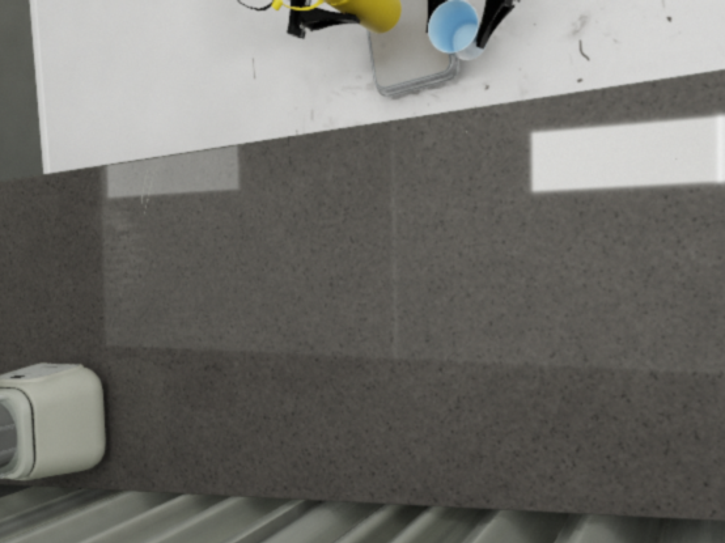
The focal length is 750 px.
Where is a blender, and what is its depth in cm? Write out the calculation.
Pixel: (68, 415)
Endpoints: (42, 363), (67, 473)
Apparent size = sqrt((67 - 42)^2 + (473 - 363)^2) = 113 px
True size: about 21.5 cm
Depth = focal length * true size / apparent size = 750 * 21.5 / 113 = 142.7 cm
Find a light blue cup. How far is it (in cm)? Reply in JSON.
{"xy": [456, 18], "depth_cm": 111.4}
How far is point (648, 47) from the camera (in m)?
1.09
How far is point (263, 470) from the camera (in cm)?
128.6
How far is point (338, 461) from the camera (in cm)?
122.3
